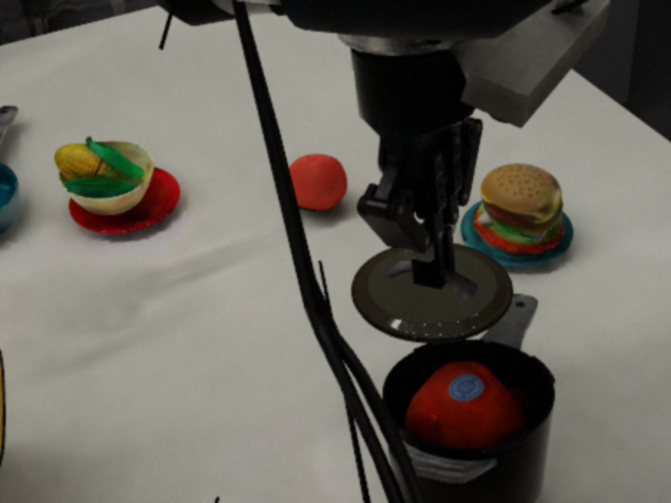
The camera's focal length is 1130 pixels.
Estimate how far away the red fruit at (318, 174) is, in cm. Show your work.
True size ≈ 5.1 cm
Edges: (313, 153), (327, 208)
Apparent size = sqrt((327 - 313)^2 + (208 - 153)^2) = 57 px
Depth = focal length * true size / apparent size = 1130 * 5.1 / 57 = 101.1 cm
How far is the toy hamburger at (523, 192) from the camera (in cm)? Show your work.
True size ≈ 6.9 cm
Edges: (480, 192), (562, 192)
Apparent size = 562 - 480 = 82 px
Depth = focal length * true size / apparent size = 1130 * 6.9 / 82 = 95.1 cm
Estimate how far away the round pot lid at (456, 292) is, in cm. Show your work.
True size ≈ 11.0 cm
Edges: (352, 300), (513, 289)
Apparent size = sqrt((513 - 352)^2 + (300 - 289)^2) = 161 px
Depth = focal length * true size / apparent size = 1130 * 11.0 / 161 = 77.2 cm
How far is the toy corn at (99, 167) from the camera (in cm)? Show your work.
True size ≈ 5.0 cm
Edges: (85, 196), (110, 146)
Apparent size = sqrt((110 - 85)^2 + (196 - 146)^2) = 56 px
Depth = focal length * true size / apparent size = 1130 * 5.0 / 56 = 100.9 cm
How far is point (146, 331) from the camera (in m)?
0.907
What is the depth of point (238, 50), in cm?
124.6
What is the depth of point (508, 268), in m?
0.973
